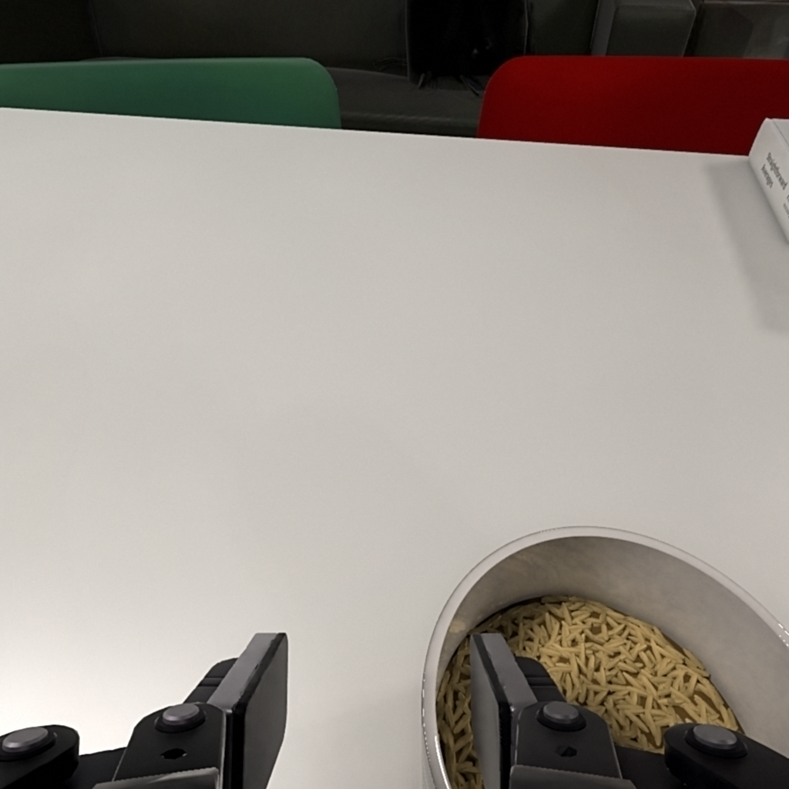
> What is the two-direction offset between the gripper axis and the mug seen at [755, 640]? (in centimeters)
right by 9.2, then up by 0.4
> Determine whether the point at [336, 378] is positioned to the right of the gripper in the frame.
no
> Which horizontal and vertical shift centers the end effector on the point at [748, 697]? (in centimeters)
right by 9.5, then down by 1.4
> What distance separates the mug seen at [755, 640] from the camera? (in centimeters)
13.6
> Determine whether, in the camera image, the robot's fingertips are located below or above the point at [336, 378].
below
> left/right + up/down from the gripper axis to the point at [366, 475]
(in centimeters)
left by 1.0, then up by 3.7
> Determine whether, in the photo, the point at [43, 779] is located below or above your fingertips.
below
